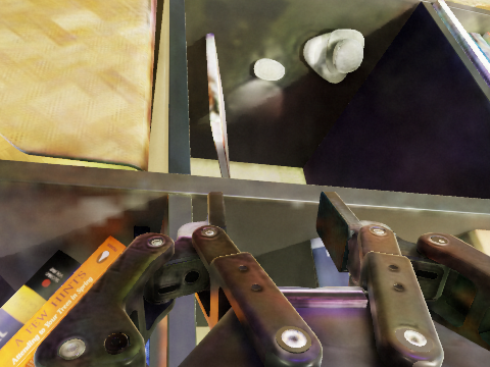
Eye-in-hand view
Which gripper-frame move puts the fingers right at the stone at x=349, y=53 in centimetres? Just the number. Positive means right and up and forward.

17, 6, 39

If I wanted my jaws lined up with the surface at x=392, y=165, how far would I slide sideways in centimetres? Just the number. Use signs: + is right.

25

Compute the distance from the fingertips to the paperback at x=224, y=151. In centimetres, please. Just the number.

30

pointing at the surface at x=38, y=123: required horizontal and vertical move
In centimetres, please. Just the number. Positive means right and up.

-15, 2

The surface at x=454, y=51: how do the jaws need to move on all three axes to get there in centimetres? Just the number. Count right and up and forward as positive.

27, 6, 31

